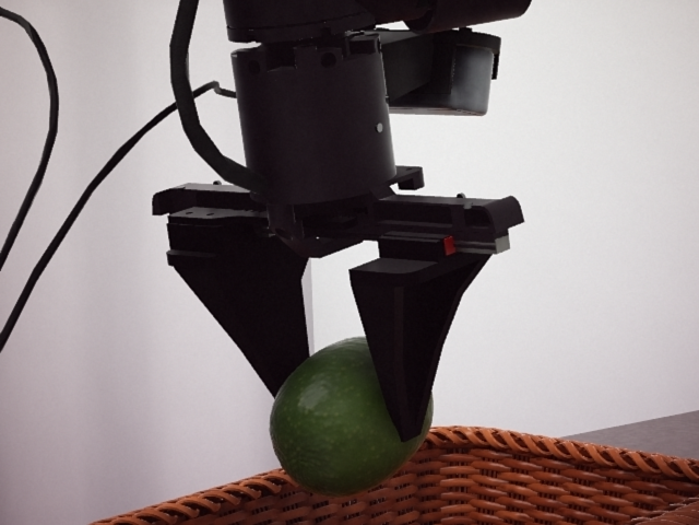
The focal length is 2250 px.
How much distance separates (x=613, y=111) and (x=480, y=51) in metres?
0.93

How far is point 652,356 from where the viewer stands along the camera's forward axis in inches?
70.58

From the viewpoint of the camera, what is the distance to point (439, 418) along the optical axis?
6.732 feet

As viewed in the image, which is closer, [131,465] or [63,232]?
[63,232]

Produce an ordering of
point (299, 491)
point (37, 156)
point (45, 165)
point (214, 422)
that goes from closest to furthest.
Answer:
point (45, 165), point (299, 491), point (37, 156), point (214, 422)

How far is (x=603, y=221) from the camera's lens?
182.5 centimetres

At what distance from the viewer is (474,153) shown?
1962 mm

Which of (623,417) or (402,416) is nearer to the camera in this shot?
(402,416)

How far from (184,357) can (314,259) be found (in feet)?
0.54

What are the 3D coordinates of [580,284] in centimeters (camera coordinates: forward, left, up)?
(185.9, -19.1, -1.8)

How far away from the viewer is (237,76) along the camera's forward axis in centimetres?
84.5

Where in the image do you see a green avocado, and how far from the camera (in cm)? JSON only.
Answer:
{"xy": [342, 395], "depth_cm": 85.6}

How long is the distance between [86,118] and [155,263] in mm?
159

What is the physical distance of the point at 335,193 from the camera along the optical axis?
83.8 centimetres

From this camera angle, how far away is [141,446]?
6.982 ft

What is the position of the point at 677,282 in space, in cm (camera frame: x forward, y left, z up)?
(175.8, -25.6, -1.6)

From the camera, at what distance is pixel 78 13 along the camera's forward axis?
6.663 feet

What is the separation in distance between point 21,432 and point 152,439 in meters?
0.14
